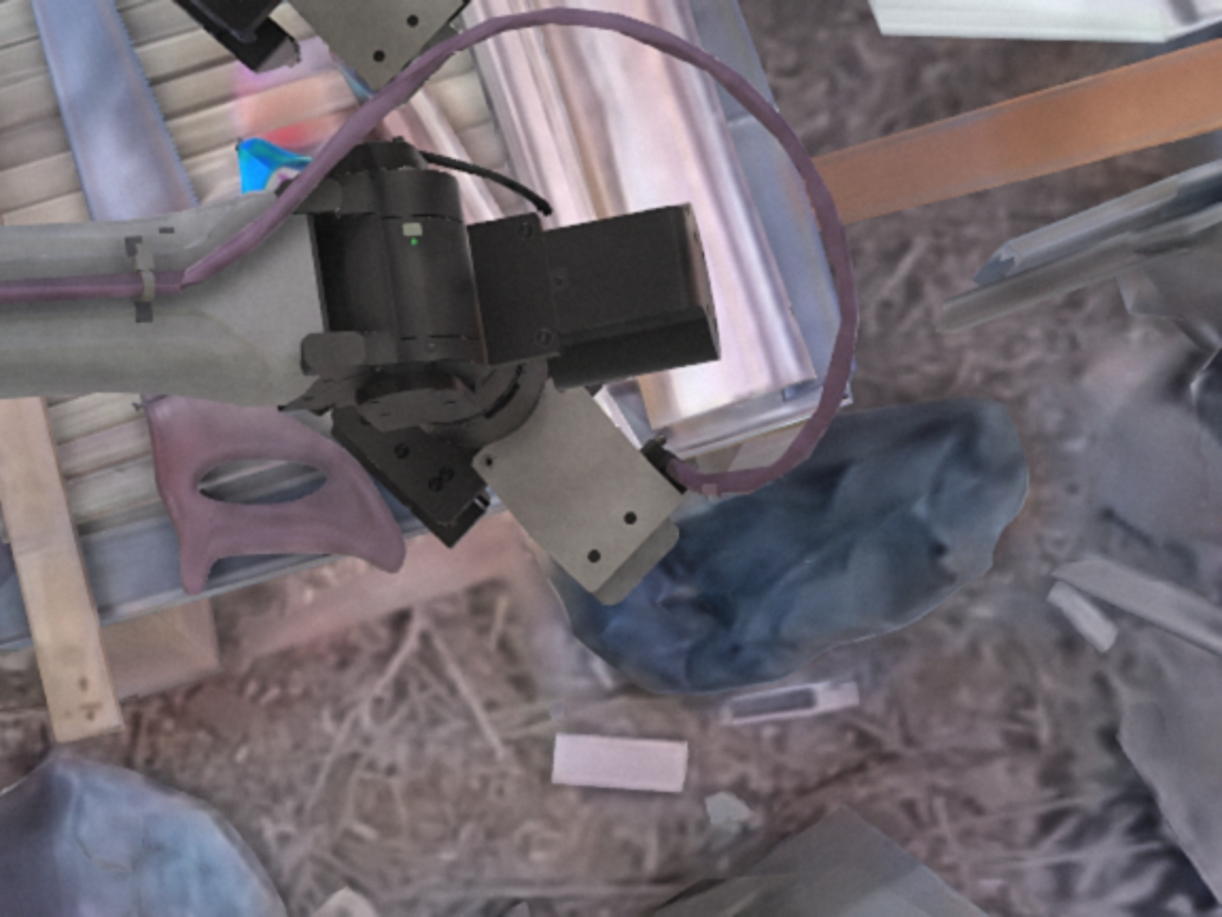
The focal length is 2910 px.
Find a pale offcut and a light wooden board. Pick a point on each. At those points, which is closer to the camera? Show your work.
Pale offcut: pixel (584, 750), depth ≈ 165.4 cm
Light wooden board: pixel (15, 446), depth ≈ 131.7 cm
Compare the depths: 131.7 < 165.4
Closer to the camera: light wooden board
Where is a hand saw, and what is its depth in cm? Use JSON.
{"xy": [208, 535], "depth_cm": 129.9}
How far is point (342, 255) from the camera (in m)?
0.943
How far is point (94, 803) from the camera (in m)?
1.620
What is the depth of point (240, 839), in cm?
162.0
